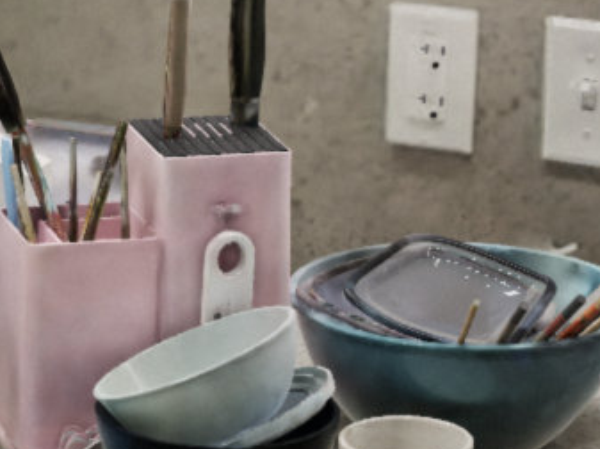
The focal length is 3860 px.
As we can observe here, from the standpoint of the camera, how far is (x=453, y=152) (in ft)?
10.182

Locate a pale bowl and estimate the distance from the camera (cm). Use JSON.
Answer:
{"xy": [186, 396], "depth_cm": 262.4}

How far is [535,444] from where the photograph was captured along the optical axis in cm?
283.1

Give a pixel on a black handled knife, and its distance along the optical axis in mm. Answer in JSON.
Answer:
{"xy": [4, 89], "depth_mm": 2793}

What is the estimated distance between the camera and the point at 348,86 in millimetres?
3123

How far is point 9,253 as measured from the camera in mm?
2787

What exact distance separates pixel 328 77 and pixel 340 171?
7.9 cm

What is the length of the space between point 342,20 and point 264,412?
541 mm

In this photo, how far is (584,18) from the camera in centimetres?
303.2

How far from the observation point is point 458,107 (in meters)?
3.092

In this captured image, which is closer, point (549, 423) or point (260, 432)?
point (260, 432)

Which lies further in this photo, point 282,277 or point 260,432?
point 282,277

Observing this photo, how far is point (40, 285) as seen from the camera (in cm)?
274.3

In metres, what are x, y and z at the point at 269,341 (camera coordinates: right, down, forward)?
(-0.021, 0.080, 2.638)

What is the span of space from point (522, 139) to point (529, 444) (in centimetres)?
34.1

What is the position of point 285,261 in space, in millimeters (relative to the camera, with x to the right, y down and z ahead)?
(-10, 26, 2797)

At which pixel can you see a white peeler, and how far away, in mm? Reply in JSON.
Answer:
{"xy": [214, 307], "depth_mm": 2770}

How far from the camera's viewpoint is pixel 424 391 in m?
2.764

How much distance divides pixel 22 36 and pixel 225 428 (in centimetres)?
67.4
